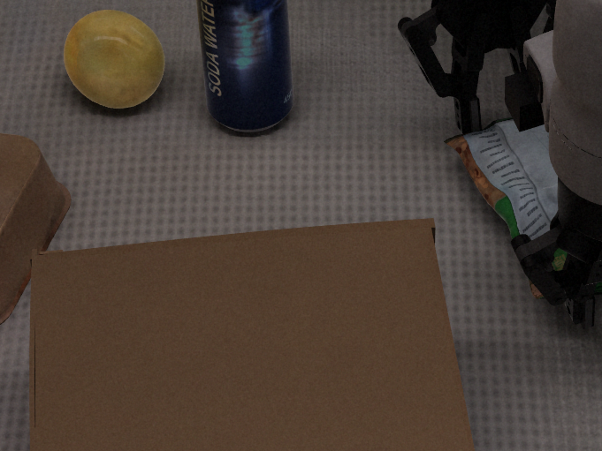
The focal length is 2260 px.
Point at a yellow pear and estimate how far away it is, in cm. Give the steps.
Pixel: (119, 78)
Endpoints: (70, 30), (157, 87)
Span in pixels = sqrt((157 - 70)**2 + (87 - 30)**2) = 104 px
Real span ~ 7.6 cm
Depth = focal length * real span / span in pixels = 2260 * 7.6 / 104 = 165.2 cm
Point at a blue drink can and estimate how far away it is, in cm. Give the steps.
Pixel: (251, 101)
Endpoints: (202, 67), (291, 61)
Span in pixels = sqrt((291 - 202)**2 + (67 - 61)**2) = 89 px
Real span ~ 6.5 cm
Depth = focal length * real span / span in pixels = 2260 * 6.5 / 89 = 165.1 cm
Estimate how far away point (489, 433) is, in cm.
145.6
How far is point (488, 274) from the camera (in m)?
1.564
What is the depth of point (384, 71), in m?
1.729
